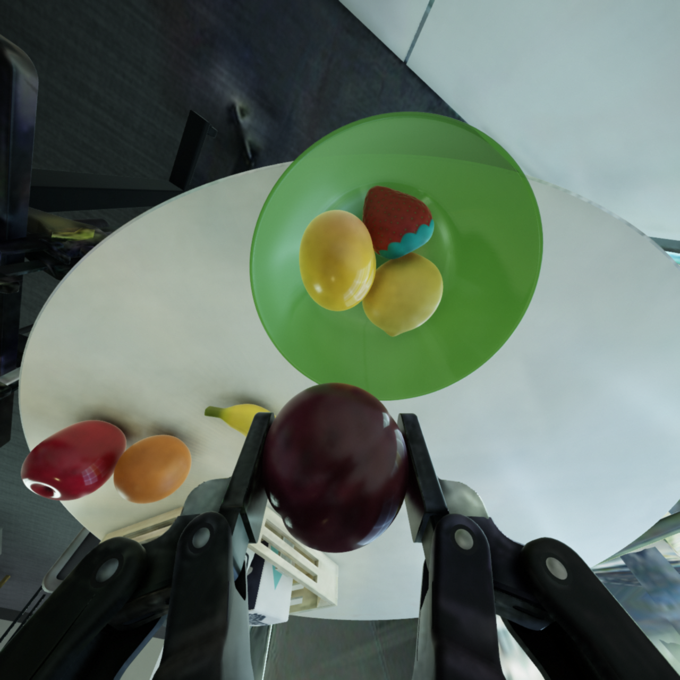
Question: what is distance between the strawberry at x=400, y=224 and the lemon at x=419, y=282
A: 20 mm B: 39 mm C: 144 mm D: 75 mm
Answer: B: 39 mm

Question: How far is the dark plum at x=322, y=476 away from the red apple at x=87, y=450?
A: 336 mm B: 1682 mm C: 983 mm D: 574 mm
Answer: A: 336 mm

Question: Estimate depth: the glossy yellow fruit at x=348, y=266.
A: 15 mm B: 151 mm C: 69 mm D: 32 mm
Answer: B: 151 mm

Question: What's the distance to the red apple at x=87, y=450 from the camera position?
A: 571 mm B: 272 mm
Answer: B: 272 mm

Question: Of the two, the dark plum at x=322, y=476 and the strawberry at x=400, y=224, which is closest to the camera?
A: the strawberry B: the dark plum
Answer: B: the dark plum

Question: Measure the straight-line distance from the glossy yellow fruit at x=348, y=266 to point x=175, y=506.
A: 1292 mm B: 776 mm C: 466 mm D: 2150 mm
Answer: C: 466 mm

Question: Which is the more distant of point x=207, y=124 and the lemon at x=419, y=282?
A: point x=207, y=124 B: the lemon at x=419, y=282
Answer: A: point x=207, y=124

